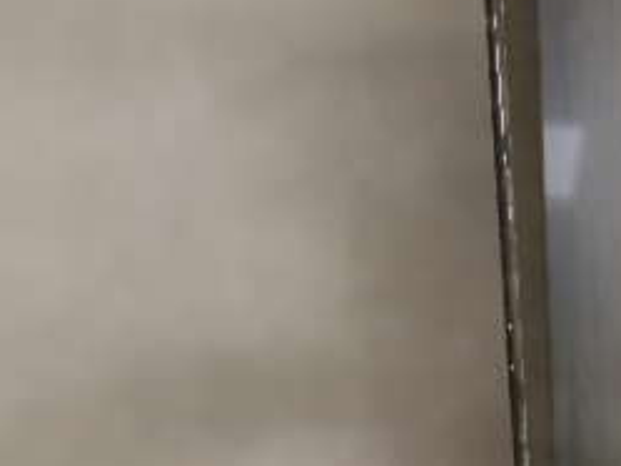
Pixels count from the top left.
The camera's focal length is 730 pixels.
Operator: The surface at (101, 332) closer than 400 mm to the lens? (yes/no)
Robot: Yes
Operator: Work out whether the surface at (537, 360) or the surface at (495, 223) is the more distant one.
Robot: The surface at (495, 223) is more distant.
Operator: Is the camera more than 120 mm away from the surface at (350, 93)? (yes/no)
Robot: Yes
Operator: What's the depth to the surface at (183, 419) (mm)?
Robot: 225 mm or so.
Operator: At what distance from the camera does the surface at (278, 3) appear (mm)?
Robot: Its depth is about 205 mm.
Operator: So how far away from us is the surface at (23, 68) in this picture (mm)?
Robot: Roughly 203 mm from the viewpoint.
